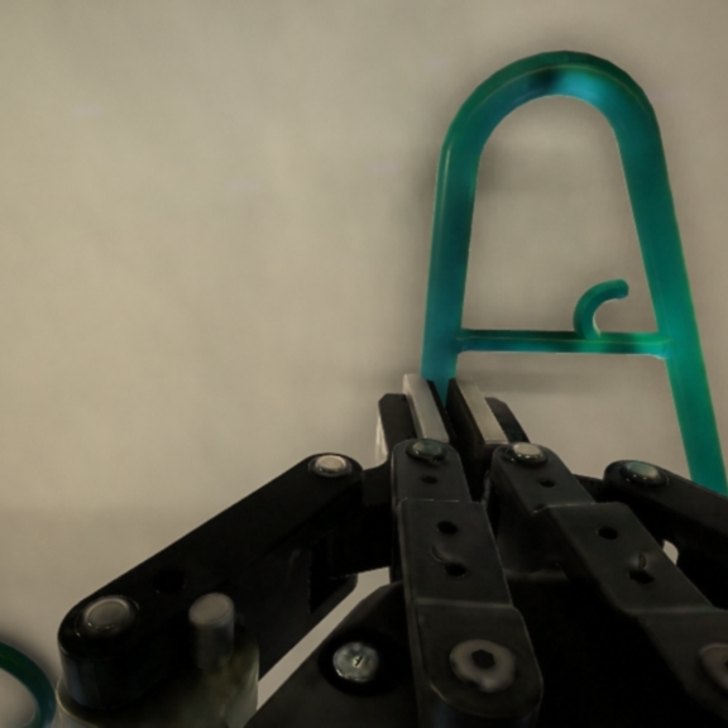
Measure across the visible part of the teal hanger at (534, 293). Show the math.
Real size ≈ 5.7 cm
Endpoints: (424, 315), (686, 265)
Size in pixels = sqrt((686 - 424)^2 + (315 - 265)^2) = 267 px
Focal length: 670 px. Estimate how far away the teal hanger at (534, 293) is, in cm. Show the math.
Distance = focal length * real size / size in pixels = 670 * 5.7 / 267 = 14.3 cm
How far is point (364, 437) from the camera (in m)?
0.203
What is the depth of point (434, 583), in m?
0.081
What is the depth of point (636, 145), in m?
0.136
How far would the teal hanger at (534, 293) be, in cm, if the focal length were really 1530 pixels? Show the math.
Distance = focal length * real size / size in pixels = 1530 * 5.7 / 267 = 32.7 cm
